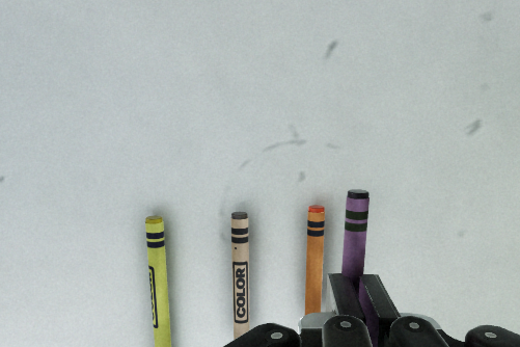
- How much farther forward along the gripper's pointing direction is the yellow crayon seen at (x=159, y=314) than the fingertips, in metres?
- ~0.043 m.
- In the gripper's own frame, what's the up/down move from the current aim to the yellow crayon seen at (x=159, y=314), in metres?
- 0.026 m down.
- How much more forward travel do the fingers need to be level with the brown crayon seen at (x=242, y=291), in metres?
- ~0.044 m.
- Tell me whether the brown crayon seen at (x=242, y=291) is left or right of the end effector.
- Left.
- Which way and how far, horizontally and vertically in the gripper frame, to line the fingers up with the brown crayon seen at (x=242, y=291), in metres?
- 0.042 m to the left and 0.016 m down.
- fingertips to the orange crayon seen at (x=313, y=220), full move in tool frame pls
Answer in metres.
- 0.009 m to the left, 0.017 m up and 0.045 m forward.
